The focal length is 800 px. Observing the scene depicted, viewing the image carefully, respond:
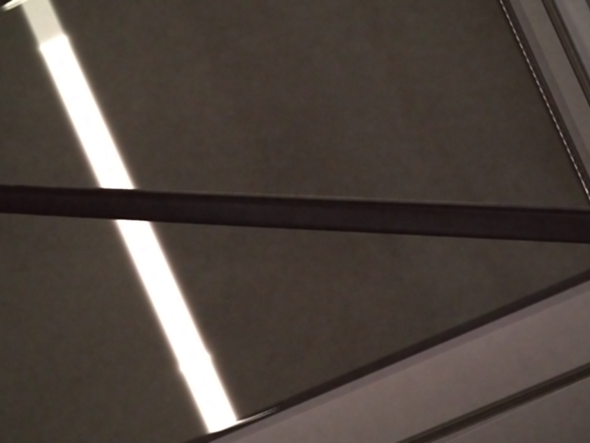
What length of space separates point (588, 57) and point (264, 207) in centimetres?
13.6

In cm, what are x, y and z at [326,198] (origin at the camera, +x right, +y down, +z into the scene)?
(0.6, -0.4, 14.3)

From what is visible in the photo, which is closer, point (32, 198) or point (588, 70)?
point (32, 198)

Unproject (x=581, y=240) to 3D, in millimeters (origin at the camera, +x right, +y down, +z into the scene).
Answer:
(49, 3, 137)

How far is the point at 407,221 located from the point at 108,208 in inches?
2.12

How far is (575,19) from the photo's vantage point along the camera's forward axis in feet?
0.766

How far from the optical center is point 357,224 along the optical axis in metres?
0.141

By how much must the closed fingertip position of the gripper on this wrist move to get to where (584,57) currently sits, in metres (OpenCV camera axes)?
(0.159, -0.043, 0.077)

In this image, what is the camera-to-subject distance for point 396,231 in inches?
5.54

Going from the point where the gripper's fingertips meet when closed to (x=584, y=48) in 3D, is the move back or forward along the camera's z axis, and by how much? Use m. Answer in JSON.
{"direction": "forward", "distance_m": 0.077}

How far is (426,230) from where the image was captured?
140 mm

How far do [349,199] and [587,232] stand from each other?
4.1 centimetres

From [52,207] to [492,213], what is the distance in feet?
0.259

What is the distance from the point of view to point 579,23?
233 millimetres

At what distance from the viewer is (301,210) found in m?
0.142

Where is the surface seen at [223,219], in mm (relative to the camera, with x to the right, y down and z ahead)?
(-13, 0, 144)

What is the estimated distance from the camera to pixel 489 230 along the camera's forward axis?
0.138 metres

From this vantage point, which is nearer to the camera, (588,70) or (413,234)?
(413,234)

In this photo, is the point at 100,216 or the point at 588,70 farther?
the point at 588,70

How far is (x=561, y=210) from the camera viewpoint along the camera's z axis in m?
0.137

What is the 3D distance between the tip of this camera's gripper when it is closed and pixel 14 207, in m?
0.024

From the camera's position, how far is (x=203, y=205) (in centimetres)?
14.4

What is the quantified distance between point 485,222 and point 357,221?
22 millimetres
